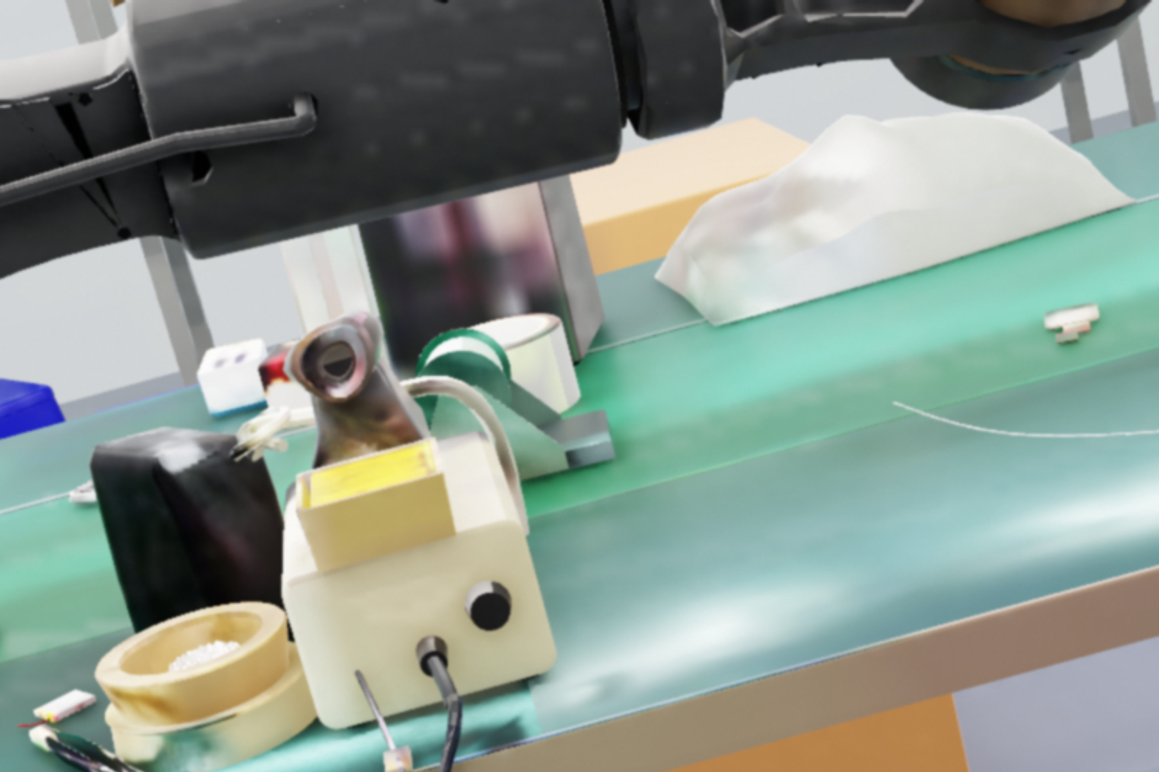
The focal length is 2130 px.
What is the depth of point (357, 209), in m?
0.558
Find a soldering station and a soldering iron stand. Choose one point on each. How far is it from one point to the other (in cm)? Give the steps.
Soldering station: at (475, 612), depth ~ 97.2 cm
Soldering iron stand: at (369, 398), depth ~ 102.9 cm
Gap across the image ~ 11.2 cm
Depth gap = 102.9 - 97.2 = 5.7 cm
Straight-line distance = sqrt(gap across the image**2 + depth gap**2) = sqrt(11.2**2 + 5.7**2) = 12.6 cm
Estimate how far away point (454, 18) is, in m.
0.534
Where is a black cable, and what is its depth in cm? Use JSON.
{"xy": [451, 747], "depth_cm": 92.8}
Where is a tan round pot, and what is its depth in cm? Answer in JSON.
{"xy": [248, 685], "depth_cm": 101.1}
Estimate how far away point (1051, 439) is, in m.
1.136
